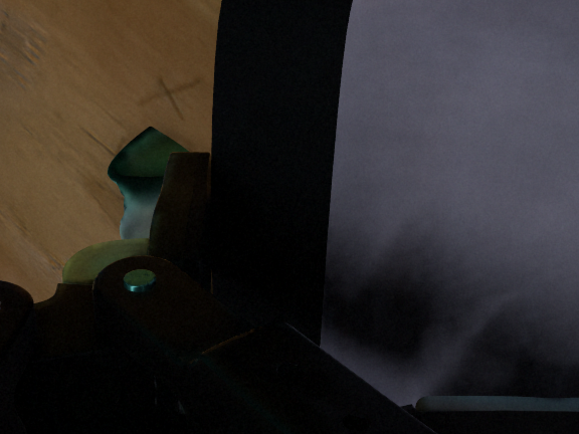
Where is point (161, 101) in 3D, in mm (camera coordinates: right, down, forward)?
(-36, -33, 257)

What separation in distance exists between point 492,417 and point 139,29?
0.182 metres

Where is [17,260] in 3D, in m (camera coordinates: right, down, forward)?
(-0.096, 0.015, 0.317)

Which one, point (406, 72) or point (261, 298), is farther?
point (261, 298)

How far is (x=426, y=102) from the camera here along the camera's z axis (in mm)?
116

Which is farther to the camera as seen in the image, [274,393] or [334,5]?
[334,5]

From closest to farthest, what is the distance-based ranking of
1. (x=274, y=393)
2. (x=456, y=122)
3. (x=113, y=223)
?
(x=274, y=393)
(x=456, y=122)
(x=113, y=223)

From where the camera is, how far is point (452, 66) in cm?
11.2

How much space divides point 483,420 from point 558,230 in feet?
0.087

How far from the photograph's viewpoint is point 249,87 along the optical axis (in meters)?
0.138

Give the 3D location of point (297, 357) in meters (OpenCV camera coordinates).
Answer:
(0.001, 0.014, 0.094)

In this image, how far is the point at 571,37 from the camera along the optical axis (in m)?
0.103

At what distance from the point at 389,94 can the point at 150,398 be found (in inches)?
1.95

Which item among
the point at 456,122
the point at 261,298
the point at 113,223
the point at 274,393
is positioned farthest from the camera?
the point at 113,223

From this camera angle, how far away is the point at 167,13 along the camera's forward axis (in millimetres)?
244

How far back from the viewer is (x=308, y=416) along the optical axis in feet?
0.282

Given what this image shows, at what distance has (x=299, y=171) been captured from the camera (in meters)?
0.135

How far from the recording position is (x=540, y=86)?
4.16 inches

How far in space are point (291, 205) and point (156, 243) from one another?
23 millimetres

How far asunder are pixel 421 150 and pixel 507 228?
0.048ft

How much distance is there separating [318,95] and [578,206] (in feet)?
0.129

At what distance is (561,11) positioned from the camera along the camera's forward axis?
104 millimetres
